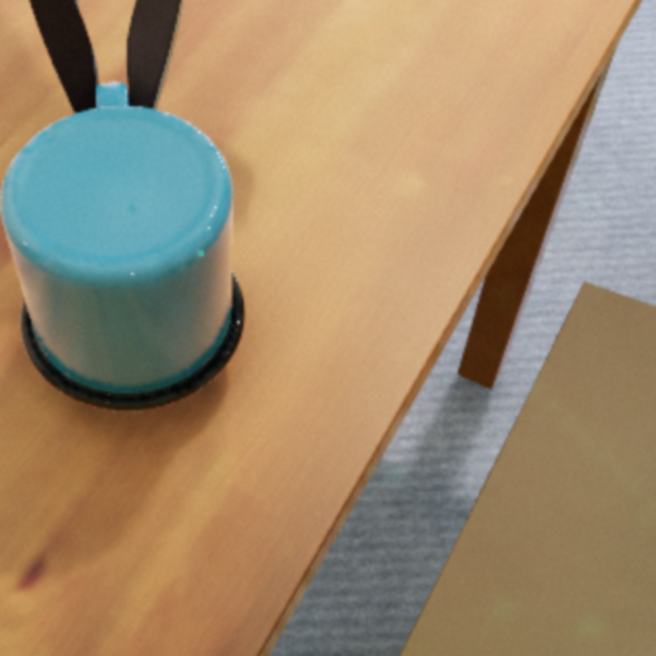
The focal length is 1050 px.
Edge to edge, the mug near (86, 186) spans 0.076 m.
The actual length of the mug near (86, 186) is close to 0.124 m.
